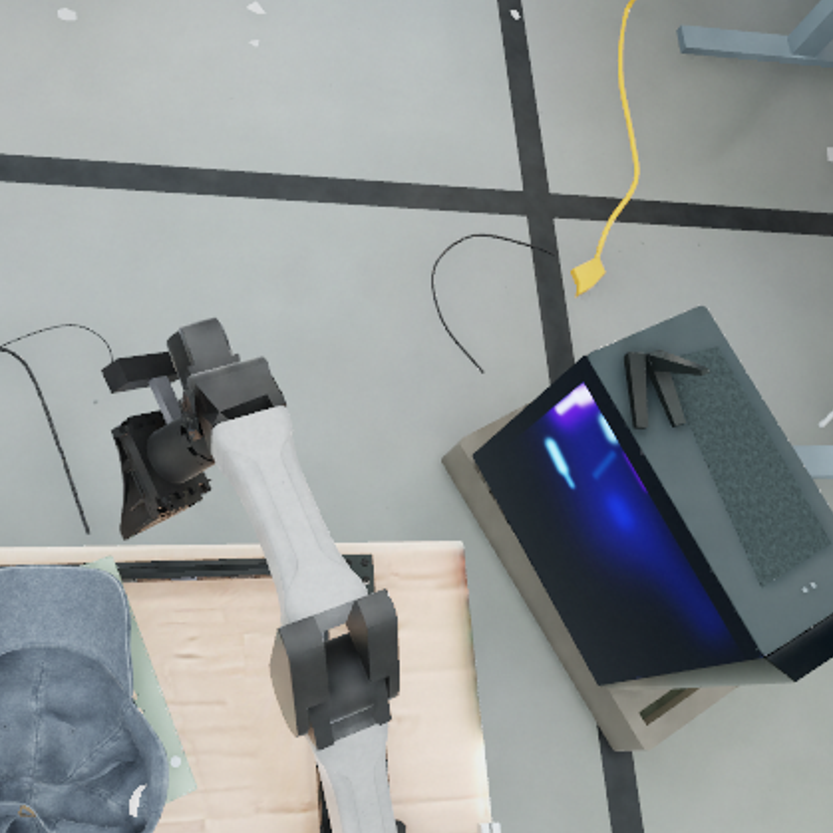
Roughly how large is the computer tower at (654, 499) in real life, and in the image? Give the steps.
True span ≈ 56.0 cm
Edge pixels: (572, 366), (767, 683)
Span in pixels = √((767 − 572)² + (683 − 366)²) = 372 px
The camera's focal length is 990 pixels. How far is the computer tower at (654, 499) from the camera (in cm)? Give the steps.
Distance = focal length × true span / span in pixels = 990 × 56.0 / 372 = 149.0 cm
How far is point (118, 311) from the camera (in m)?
2.09
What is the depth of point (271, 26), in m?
2.43
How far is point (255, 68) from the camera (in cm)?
237.5
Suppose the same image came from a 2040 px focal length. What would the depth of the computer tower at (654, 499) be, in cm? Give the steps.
Distance = focal length × true span / span in pixels = 2040 × 56.0 / 372 = 307.1 cm
